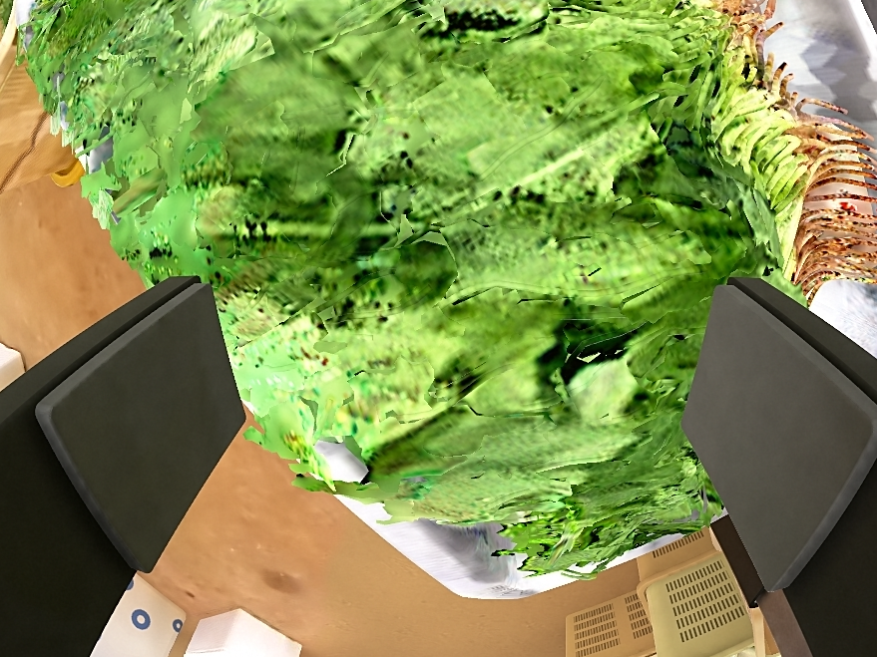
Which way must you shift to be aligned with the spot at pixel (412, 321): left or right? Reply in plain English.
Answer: Left, I think.
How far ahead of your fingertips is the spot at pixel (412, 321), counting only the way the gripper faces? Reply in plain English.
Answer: 48 millimeters more.
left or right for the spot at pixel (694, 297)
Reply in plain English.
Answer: Right.
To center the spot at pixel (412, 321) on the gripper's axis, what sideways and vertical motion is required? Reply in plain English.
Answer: Go 14 millimeters to the left and 16 millimeters down.
